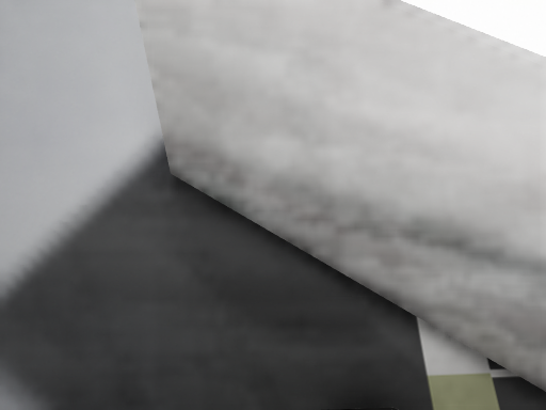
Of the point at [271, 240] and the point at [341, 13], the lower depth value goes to the point at [341, 13].
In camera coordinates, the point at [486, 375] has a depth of 0.11 metres.
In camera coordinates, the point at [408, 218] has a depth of 0.10 metres.
